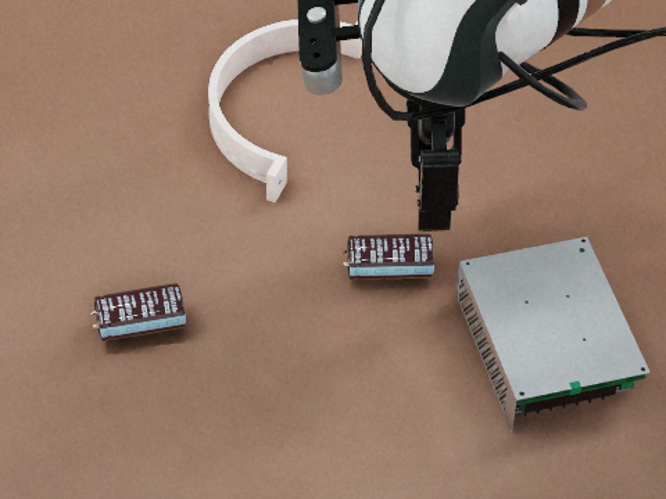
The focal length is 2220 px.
1. between point (451, 419) and point (398, 112) which is further from camera
[A] point (451, 419) [B] point (398, 112)
[A]
2. How far away from the viewer does the electrolytic capacitor seen at (136, 316) sit?
[A] 0.65 meters [B] 1.01 meters [C] 2.43 meters [D] 1.56 meters
[D]
3. From where this photo was taken, how far away is the dark brown cylinder seen at (398, 254)?
[A] 1.60 meters [B] 0.47 meters [C] 0.87 meters
[A]
4. The white curved bracket seen at (253, 49) is how far from the camera?
[A] 0.37 meters [B] 0.80 meters [C] 1.76 meters
[C]
5. how far apart the electrolytic capacitor seen at (136, 316) and the white curved bracket seen at (253, 49)
[A] 0.19 meters [B] 0.07 meters [C] 0.12 meters [D] 0.30 meters
[D]
6. distance camera the silver power supply seen at (586, 343)
[A] 1.54 meters [B] 2.57 meters
[A]
7. How far into the scene is point (317, 289), counting from the camera?
[A] 1.62 meters [B] 2.73 meters
[A]
8. How far from the dark brown cylinder seen at (398, 254) is the silver power supply seen at (586, 343)?
[A] 0.28 meters [B] 0.09 meters [C] 0.16 meters
[C]
